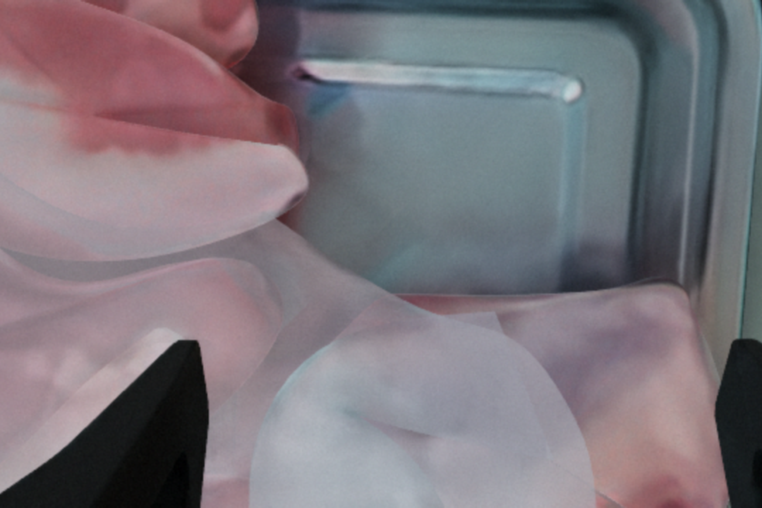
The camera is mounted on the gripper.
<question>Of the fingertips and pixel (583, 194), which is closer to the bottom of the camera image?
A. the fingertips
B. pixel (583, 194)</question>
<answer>A. the fingertips</answer>
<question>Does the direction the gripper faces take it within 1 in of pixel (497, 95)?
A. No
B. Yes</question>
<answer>A. No</answer>
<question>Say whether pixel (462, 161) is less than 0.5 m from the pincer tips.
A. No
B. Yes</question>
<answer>B. Yes</answer>
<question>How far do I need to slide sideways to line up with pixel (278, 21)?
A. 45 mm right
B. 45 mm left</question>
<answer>B. 45 mm left</answer>
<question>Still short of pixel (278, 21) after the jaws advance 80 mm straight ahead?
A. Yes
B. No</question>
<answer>A. Yes</answer>
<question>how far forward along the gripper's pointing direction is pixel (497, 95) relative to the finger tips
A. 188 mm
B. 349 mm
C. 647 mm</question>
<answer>A. 188 mm</answer>
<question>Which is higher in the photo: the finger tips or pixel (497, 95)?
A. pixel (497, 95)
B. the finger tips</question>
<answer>A. pixel (497, 95)</answer>
